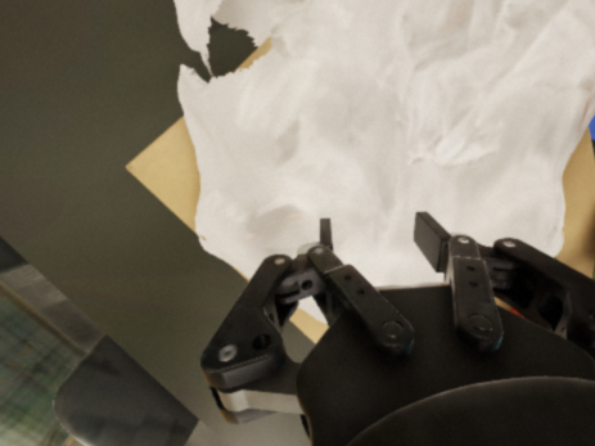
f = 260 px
camera distance the surface at x=23, y=9 minus the surface at x=255, y=35 (cm): 23.4
camera depth of the surface at x=43, y=117 (cm): 49.6
the surface at x=100, y=134 rearward offset from the surface at x=404, y=27 (cm): 36.2
distance from the surface at x=404, y=27 to the surface at x=100, y=134 (cm): 53.3
spatial distance the surface at x=255, y=35 to the surface at x=43, y=117 (cm): 48.7
